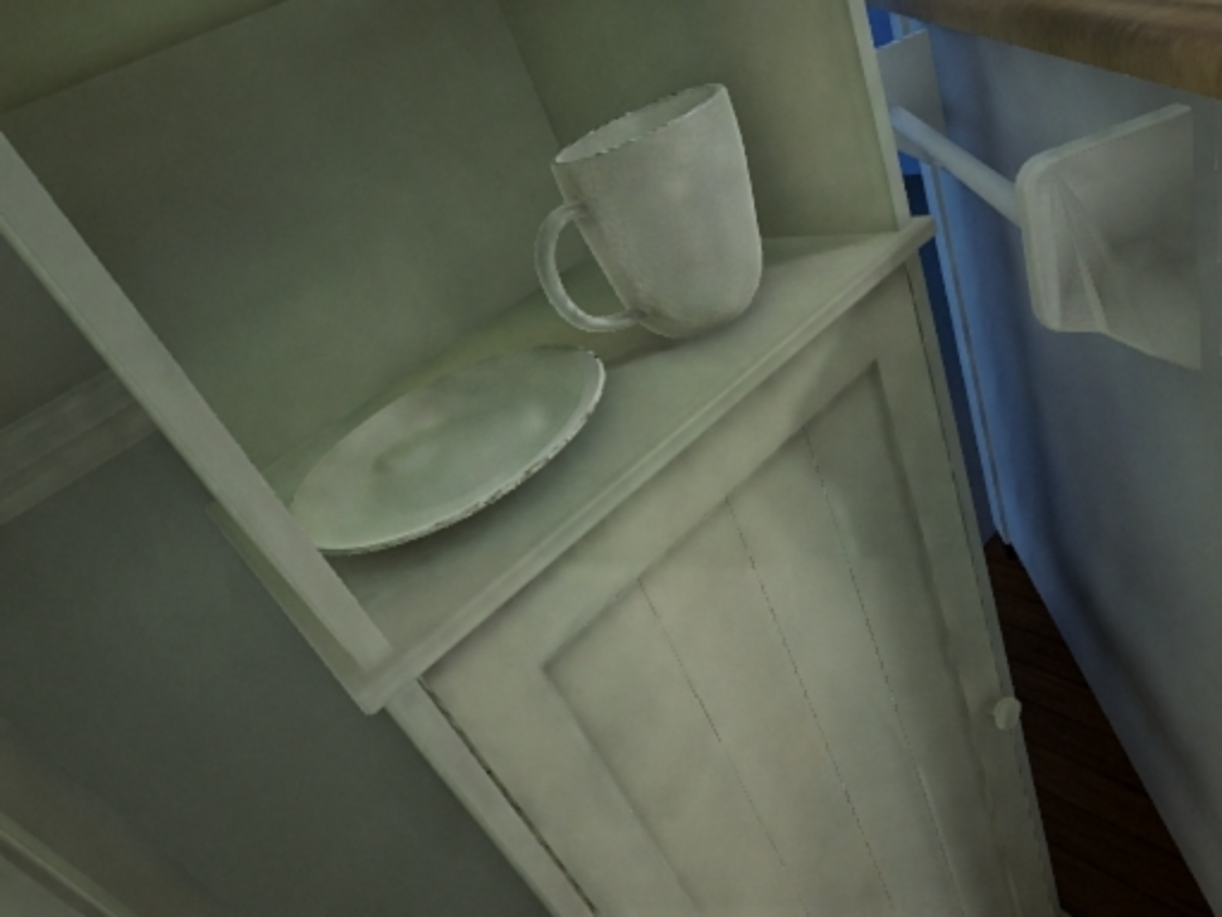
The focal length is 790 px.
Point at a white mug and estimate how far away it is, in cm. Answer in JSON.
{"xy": [693, 242], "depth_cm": 39.0}
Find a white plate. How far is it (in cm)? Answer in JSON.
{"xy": [397, 488], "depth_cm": 41.5}
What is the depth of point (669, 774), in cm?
41.7
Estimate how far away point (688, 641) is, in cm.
40.7
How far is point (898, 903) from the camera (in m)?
0.597
